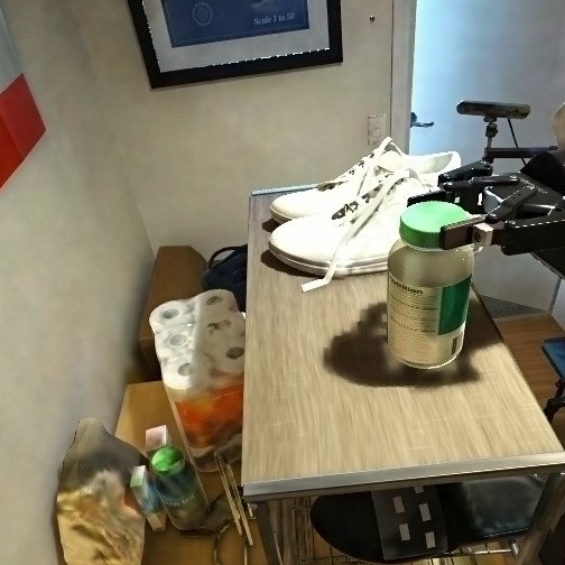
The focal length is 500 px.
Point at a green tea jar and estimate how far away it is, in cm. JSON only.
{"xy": [175, 478], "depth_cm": 101.4}
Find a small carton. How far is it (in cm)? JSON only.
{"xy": [144, 493], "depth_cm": 100.6}
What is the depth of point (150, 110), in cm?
170.8
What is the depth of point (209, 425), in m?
1.100
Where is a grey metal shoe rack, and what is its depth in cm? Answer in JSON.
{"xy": [425, 433], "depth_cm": 48.4}
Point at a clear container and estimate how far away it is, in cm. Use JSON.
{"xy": [444, 283], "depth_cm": 44.8}
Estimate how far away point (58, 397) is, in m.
1.091
